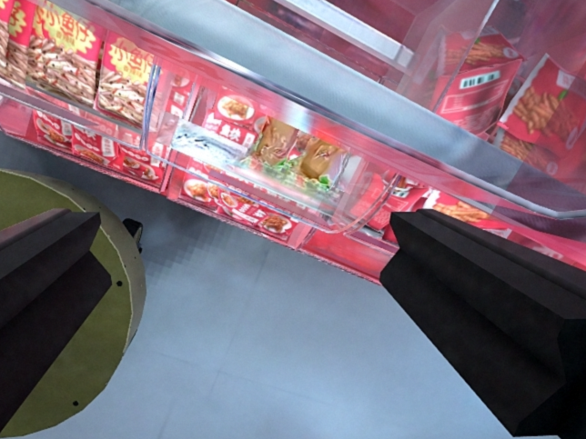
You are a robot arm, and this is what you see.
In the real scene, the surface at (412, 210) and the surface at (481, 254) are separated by 433 millimeters, point to point.
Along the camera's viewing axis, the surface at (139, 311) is 765 millimeters out.
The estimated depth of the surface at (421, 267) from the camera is 88 millimeters.
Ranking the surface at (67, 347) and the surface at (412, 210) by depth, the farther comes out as the surface at (67, 347).
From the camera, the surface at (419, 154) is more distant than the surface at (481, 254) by 78 millimeters.
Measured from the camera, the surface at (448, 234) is 78 millimeters away.
